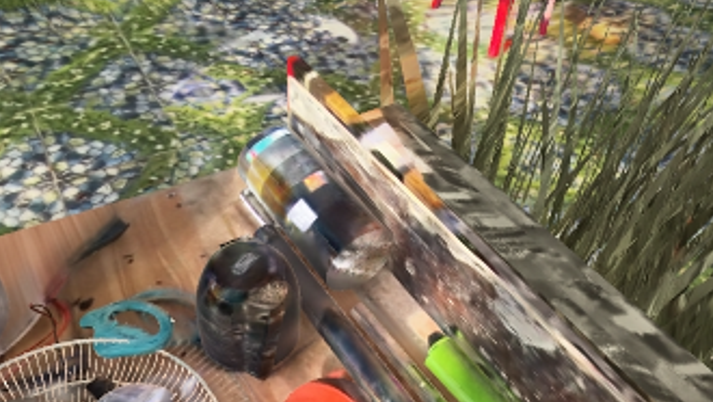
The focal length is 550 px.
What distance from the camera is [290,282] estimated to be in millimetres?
669

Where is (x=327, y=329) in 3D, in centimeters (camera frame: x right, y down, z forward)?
(-3.8, 16.8, 71.9)

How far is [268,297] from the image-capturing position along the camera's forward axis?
64.1cm

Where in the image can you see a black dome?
(268, 325)

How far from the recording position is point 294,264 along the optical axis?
0.783 metres

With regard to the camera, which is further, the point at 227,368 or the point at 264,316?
the point at 227,368

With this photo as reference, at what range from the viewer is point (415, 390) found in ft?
2.257

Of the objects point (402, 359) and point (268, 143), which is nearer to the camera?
point (402, 359)

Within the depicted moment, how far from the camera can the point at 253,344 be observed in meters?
0.665

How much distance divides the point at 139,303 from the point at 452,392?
417mm

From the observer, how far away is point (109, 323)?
71.1cm

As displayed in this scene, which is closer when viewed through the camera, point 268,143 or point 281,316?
point 281,316

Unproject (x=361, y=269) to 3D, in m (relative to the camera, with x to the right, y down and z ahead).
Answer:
(0.008, 0.097, 0.782)

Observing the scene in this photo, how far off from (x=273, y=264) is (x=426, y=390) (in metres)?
0.245

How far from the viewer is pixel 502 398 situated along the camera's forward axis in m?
0.660

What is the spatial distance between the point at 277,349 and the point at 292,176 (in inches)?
9.91

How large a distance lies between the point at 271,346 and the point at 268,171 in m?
0.274

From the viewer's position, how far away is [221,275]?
64.5 cm
